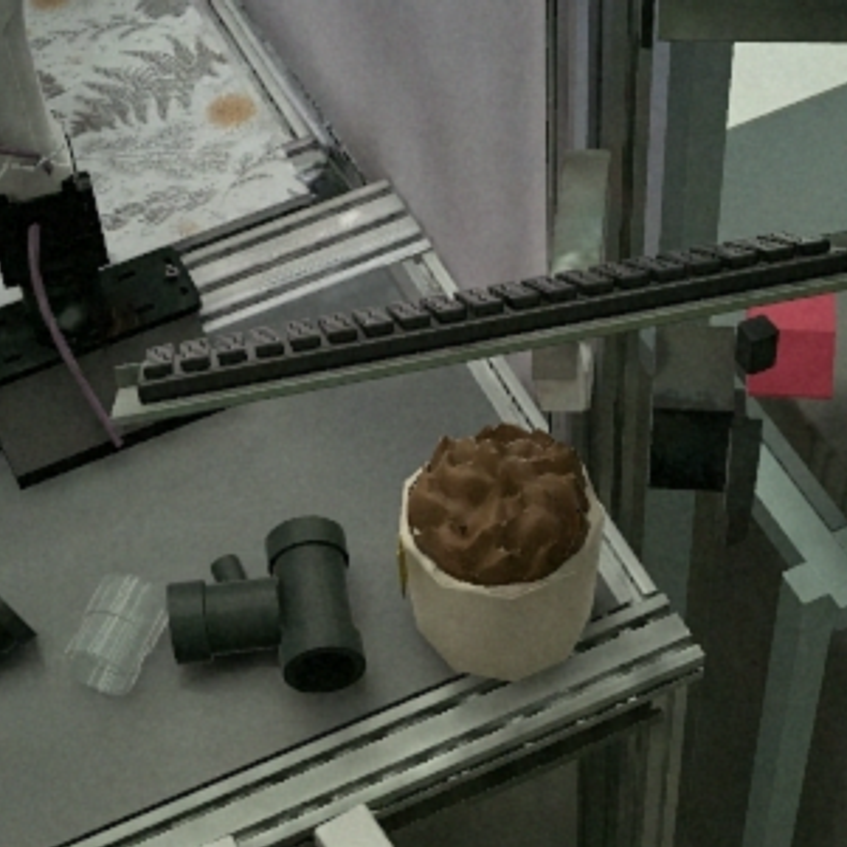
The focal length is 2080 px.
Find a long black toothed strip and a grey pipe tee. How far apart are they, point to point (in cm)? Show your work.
Long black toothed strip: at (170, 372), depth ≈ 105.2 cm
Grey pipe tee: at (218, 626), depth ≈ 143.0 cm
Difference in the image plane ≈ 14.3 cm
Depth difference = 143.0 − 105.2 = 37.8 cm
Straight-line distance = √(difference in the image plane² + depth difference²) = √(14.3² + 37.8²) = 40.4 cm
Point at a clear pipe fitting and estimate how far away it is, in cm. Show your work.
Pixel: (128, 617)
Edge pixels: (90, 686), (144, 579)
Span in the image = √((144 − 90)² + (686 − 579)²) = 120 px
True span ≈ 8.4 cm
Depth = focal length × true span ÷ span in the image = 2080 × 8.4 ÷ 120 = 145.6 cm
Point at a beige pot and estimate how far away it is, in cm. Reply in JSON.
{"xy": [476, 617], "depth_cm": 137.5}
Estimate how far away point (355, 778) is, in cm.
140.9
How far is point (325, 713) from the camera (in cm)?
143.8
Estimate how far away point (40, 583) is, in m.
1.52
